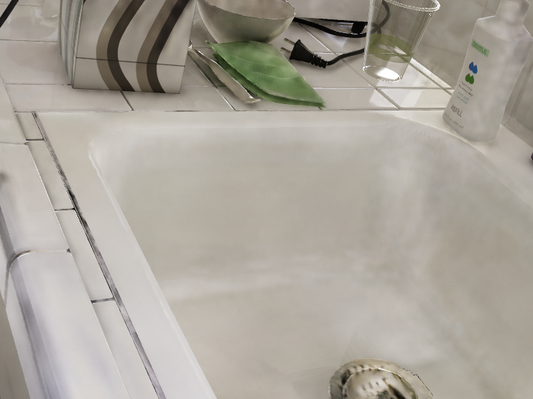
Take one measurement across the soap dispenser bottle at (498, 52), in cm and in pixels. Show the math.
Physical size ≈ 6.9 cm
Edges: (469, 42), (524, 62)
Size in the image = sqrt((524 - 469)^2 + (62 - 42)^2) = 59 px
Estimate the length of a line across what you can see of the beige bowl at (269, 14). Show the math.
Physical size ≈ 12.2 cm
Edges: (199, 12), (295, 14)
Size in the image = sqrt((295 - 199)^2 + (14 - 12)^2) = 96 px
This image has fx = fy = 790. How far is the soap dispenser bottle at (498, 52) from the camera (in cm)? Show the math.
Distance from the camera = focal length * physical size / size in the image = 790 * 6.9 / 59 = 92.4 cm
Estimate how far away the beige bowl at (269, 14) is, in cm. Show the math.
Distance from the camera = focal length * physical size / size in the image = 790 * 12.2 / 96 = 100.4 cm
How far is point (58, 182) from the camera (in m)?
0.644
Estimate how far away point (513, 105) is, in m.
1.000
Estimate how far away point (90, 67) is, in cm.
79.4
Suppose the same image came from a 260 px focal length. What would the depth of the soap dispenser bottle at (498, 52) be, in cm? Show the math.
Distance from the camera = focal length * physical size / size in the image = 260 * 6.9 / 59 = 30.4 cm
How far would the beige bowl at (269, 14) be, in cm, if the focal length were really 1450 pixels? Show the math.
Distance from the camera = focal length * physical size / size in the image = 1450 * 12.2 / 96 = 184.3 cm
